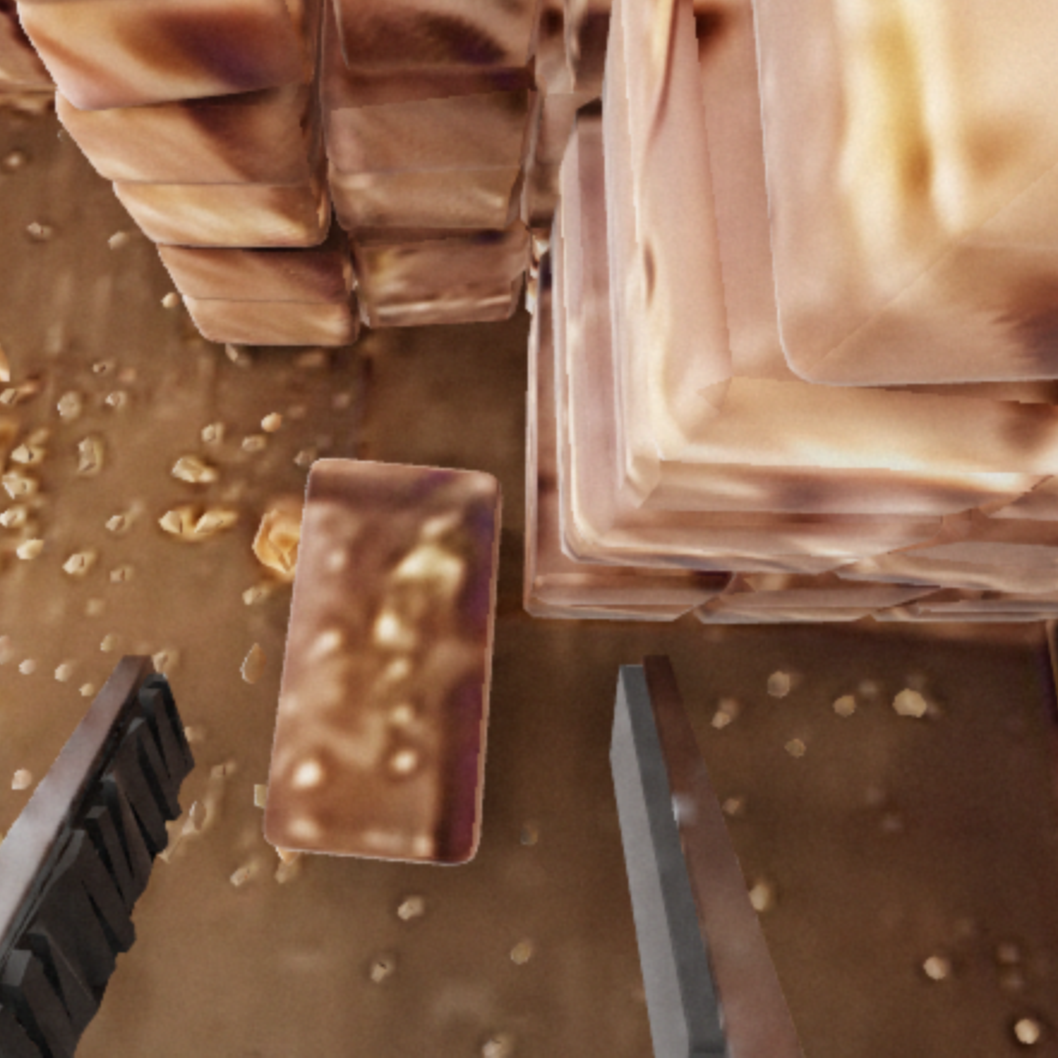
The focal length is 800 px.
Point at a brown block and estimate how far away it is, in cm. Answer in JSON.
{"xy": [361, 785], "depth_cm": 10.6}
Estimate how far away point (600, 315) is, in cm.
9.0
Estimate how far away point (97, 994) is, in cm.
9.1
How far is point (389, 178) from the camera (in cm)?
11.6
